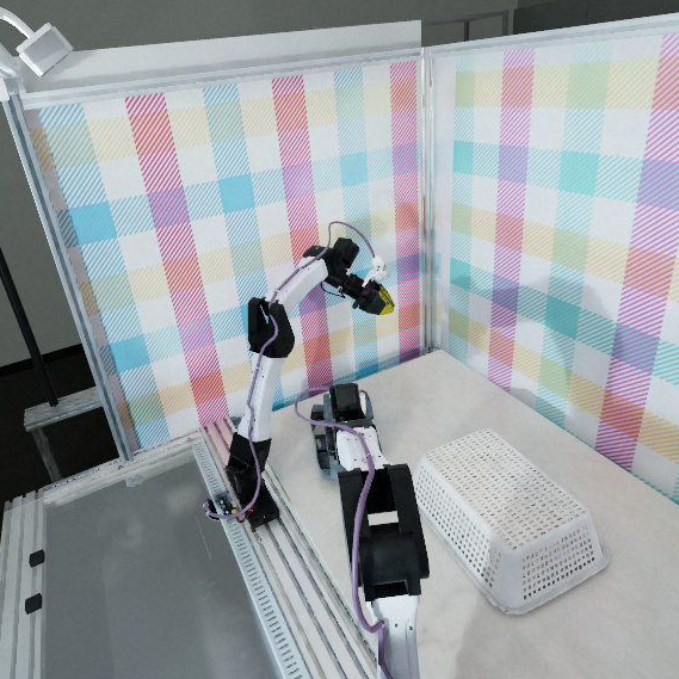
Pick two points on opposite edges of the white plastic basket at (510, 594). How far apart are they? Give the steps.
True size ≈ 25.0 cm
Opposite edges: (454, 557), (552, 479)
Size in pixels = √((552 - 454)² + (557 - 479)²) = 125 px
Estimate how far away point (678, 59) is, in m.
0.835
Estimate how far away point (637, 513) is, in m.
1.015
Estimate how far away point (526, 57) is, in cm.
109.2
